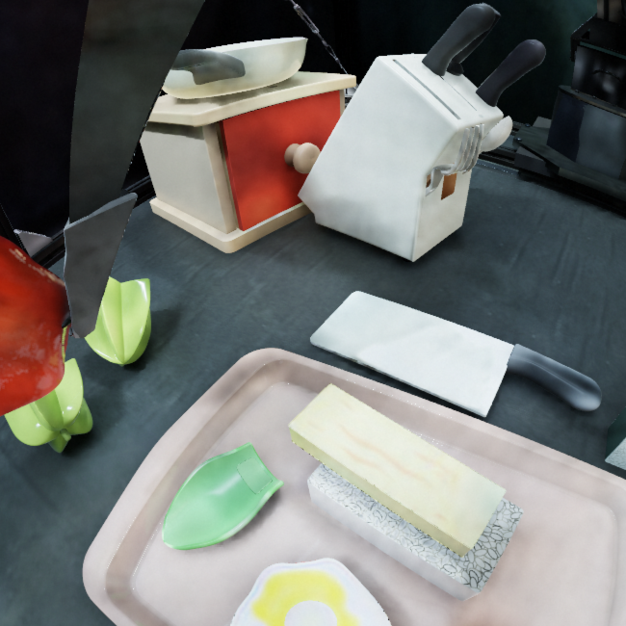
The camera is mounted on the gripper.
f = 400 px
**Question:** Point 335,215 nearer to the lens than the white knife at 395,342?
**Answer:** no

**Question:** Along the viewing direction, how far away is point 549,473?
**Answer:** 5.6 inches

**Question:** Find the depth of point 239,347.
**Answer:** 8.8 inches

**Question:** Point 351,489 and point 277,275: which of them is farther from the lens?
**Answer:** point 277,275

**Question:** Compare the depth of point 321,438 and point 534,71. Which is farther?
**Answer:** point 534,71

